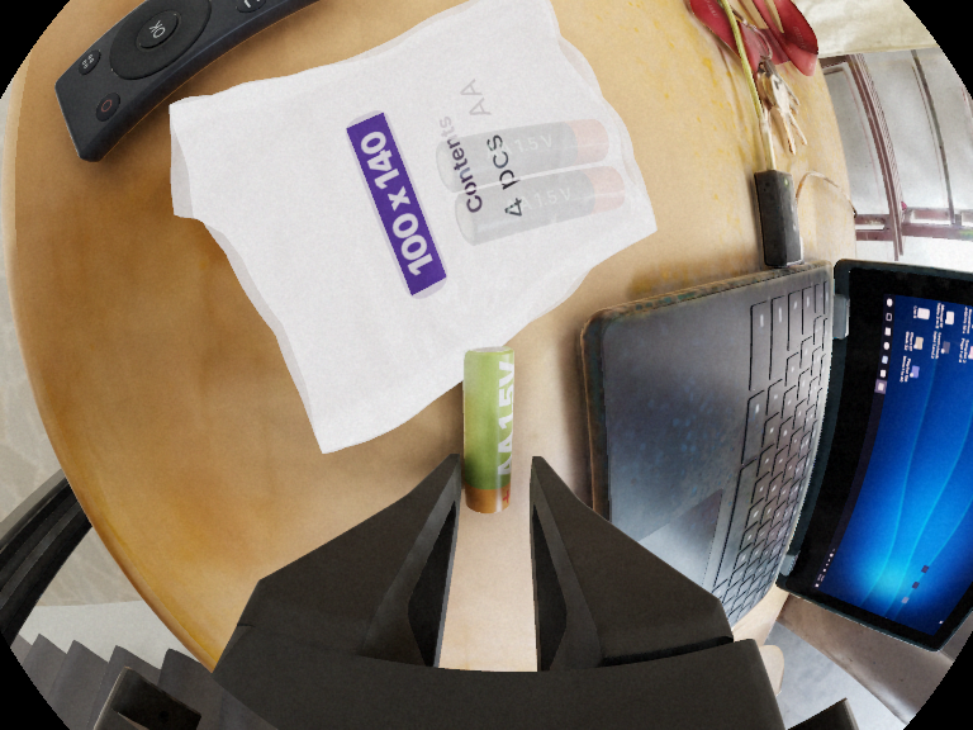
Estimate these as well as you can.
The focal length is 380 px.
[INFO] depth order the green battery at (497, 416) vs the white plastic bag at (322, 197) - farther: green battery
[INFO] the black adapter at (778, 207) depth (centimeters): 13
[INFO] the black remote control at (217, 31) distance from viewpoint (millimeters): 54
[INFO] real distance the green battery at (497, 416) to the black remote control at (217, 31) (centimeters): 14
